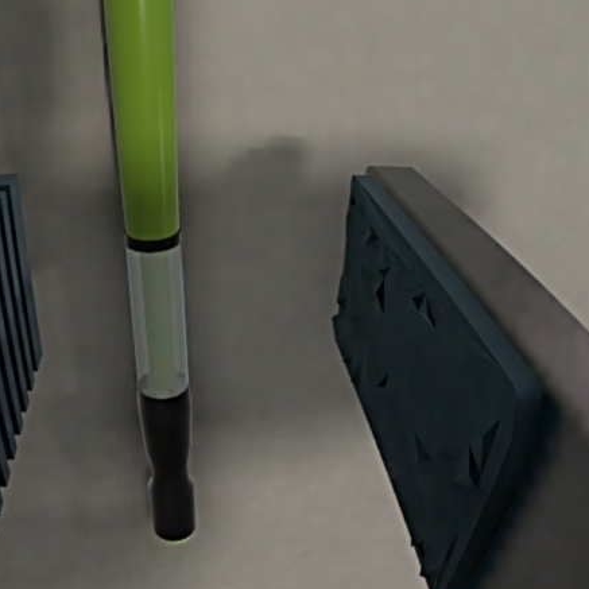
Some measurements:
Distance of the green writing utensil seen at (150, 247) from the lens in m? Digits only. 0.097
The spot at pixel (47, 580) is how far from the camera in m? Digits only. 0.143
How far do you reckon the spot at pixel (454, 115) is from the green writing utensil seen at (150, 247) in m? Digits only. 0.055
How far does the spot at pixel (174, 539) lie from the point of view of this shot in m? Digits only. 0.129
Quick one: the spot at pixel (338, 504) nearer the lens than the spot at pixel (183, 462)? No
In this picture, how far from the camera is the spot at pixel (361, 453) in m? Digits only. 0.137
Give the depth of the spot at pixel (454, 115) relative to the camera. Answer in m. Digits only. 0.105
